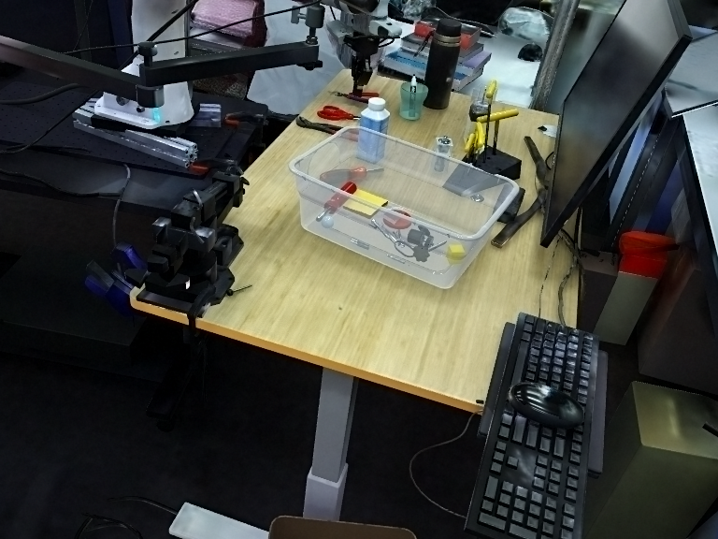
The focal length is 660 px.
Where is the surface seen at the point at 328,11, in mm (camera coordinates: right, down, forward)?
(-109, -919, 2337)

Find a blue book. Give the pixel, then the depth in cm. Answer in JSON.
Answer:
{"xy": [392, 64], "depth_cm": 211.6}

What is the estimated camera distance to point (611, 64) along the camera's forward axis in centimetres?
141.1

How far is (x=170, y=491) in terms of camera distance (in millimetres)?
1703

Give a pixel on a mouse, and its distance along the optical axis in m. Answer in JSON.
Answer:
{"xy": [559, 411], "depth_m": 0.908}

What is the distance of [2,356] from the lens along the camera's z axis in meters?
1.999

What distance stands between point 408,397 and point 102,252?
4.184 ft

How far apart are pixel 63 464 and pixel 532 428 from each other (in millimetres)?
1340

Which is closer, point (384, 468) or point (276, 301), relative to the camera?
point (276, 301)

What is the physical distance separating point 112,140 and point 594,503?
1362mm

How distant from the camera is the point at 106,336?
184.8 centimetres

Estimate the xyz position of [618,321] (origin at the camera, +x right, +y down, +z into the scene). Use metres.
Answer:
(0.909, 0.182, 2.309)

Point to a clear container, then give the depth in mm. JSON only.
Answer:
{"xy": [382, 169], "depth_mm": 1421}

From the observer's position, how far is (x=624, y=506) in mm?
1359

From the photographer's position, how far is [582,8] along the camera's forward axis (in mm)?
3015

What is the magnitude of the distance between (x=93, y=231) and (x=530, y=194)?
5.749ft

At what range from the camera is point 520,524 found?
0.804 m

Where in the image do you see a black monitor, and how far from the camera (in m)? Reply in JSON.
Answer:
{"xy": [617, 100], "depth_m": 1.202}

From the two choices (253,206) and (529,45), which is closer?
(253,206)

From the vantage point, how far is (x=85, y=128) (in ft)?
5.059

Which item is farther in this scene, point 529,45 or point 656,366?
point 529,45
